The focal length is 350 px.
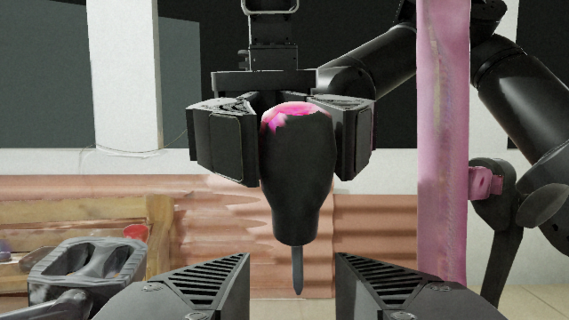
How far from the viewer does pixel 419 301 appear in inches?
3.30

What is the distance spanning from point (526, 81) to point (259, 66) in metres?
0.356

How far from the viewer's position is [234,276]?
0.351ft

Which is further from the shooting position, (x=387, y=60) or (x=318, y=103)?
(x=387, y=60)

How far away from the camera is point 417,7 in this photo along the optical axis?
0.598 feet

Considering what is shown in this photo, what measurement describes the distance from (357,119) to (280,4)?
0.745 feet

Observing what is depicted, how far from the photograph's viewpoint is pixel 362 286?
0.315 ft

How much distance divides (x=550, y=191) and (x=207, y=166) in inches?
7.66

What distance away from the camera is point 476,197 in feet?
0.626

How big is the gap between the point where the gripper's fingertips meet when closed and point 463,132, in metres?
0.119

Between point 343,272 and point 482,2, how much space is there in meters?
0.525

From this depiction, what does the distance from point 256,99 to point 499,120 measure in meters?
0.391

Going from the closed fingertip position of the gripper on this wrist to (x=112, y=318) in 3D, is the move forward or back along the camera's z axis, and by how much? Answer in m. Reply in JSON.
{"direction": "back", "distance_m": 0.069}

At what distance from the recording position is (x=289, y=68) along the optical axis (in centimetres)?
31.0

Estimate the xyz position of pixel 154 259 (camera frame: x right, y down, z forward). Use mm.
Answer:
(-700, 533, 1882)

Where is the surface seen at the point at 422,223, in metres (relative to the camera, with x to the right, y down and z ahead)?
(0.078, 0.036, 0.197)

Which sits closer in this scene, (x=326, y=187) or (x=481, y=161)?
(x=326, y=187)

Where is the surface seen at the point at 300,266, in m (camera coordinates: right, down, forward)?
(0.008, 0.049, 0.162)

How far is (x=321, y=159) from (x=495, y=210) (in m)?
0.132

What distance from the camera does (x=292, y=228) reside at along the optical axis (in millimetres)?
143

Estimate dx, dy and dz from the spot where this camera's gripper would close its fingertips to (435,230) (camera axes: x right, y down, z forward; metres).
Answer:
(0.079, -0.013, 0.050)

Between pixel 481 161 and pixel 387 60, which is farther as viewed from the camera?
pixel 387 60

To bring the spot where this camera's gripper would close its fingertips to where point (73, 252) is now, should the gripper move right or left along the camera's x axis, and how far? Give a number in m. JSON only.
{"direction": "left", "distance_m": 0.165}

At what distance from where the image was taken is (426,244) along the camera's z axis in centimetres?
19.6

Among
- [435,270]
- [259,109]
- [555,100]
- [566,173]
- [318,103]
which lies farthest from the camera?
[555,100]

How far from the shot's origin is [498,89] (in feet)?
1.530

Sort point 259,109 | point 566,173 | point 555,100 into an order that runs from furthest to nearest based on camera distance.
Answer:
1. point 555,100
2. point 566,173
3. point 259,109
